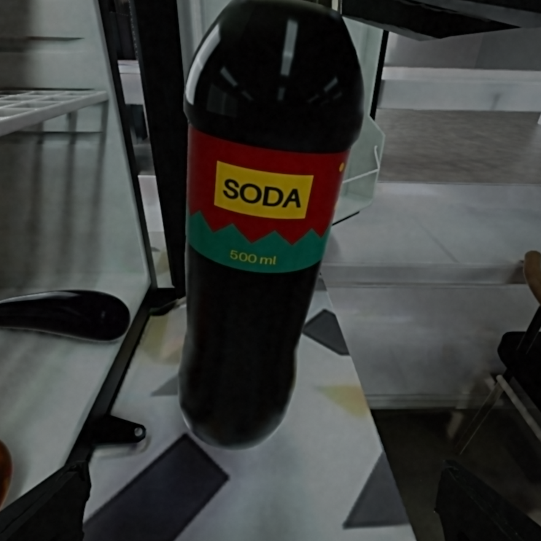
measured depth of point column 48, row 61 = 0.30 m.
the cola bottle @ column 260, row 72 camera range = 0.09 m.
depth to point column 104, row 147 = 0.35 m.
further back: point column 256, row 213 or the dark eggplant @ column 97, row 309 = The dark eggplant @ column 97, row 309.
point-to-point distance the cola bottle @ column 260, row 72–the dark eggplant @ column 97, row 309 = 0.29 m.
camera-to-point column 266, row 276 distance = 0.13 m.
line length point column 266, row 276 to point column 209, row 128 = 0.05 m.
